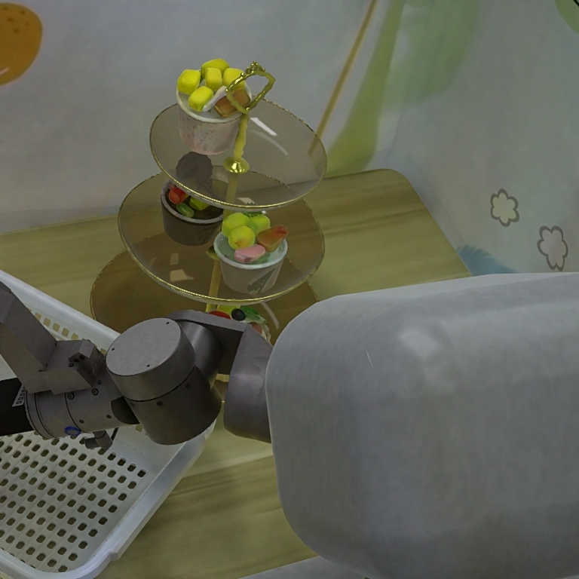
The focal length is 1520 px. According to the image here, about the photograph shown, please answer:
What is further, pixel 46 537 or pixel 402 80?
pixel 402 80

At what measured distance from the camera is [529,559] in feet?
1.863

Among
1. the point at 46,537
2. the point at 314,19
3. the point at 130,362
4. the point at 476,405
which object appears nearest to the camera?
the point at 476,405

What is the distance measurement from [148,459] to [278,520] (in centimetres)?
13.0

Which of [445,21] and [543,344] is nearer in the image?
[543,344]

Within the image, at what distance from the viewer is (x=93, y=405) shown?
3.954 ft

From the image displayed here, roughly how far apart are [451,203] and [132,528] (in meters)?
0.654

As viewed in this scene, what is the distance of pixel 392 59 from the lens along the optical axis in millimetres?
1621

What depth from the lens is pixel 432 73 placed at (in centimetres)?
166.0

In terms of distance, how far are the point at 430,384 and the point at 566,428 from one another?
5.7 centimetres

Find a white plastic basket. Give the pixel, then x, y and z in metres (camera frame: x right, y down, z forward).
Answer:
(135, 453), at (-0.140, 0.149, 1.381)

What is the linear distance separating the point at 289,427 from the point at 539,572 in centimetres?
11.9

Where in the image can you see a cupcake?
(246, 258)

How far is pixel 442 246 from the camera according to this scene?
1.689m

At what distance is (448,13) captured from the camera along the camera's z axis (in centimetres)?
160.5

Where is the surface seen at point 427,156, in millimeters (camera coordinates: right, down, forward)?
(159, -153, 1751)

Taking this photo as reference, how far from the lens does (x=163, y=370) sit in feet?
3.803

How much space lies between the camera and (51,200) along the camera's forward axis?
5.245 feet

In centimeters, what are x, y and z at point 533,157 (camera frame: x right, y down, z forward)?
(24.5, -13.3, 152.7)
